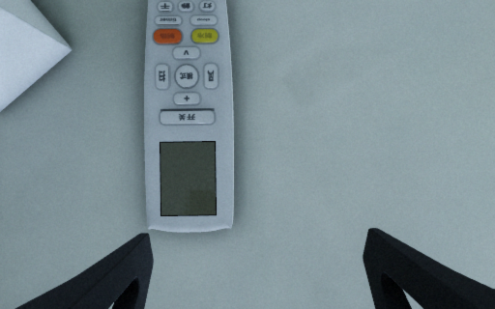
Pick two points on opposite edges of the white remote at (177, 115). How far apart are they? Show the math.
Real size ≈ 4.8 cm
Edges: (144, 115), (233, 115)
Apparent size = 233 - 144 = 89 px
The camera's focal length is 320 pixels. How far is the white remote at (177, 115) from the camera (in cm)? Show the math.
Distance from the camera = focal length * real size / apparent size = 320 * 4.8 / 89 = 17.3 cm
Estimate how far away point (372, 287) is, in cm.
10.4
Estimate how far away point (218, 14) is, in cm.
17.0
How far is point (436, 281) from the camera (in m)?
0.071
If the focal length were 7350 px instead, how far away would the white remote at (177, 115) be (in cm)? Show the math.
Distance from the camera = focal length * real size / apparent size = 7350 * 4.8 / 89 = 396.4 cm
